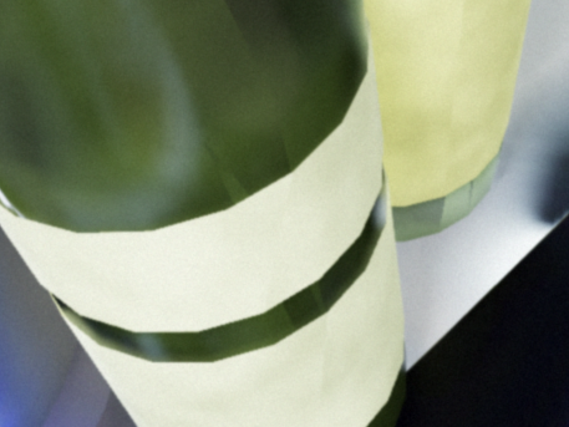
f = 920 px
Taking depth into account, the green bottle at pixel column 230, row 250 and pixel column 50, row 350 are 9 centimetres apart.
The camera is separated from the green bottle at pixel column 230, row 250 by 14 centimetres.
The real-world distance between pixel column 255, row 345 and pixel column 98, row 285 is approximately 3 centimetres.
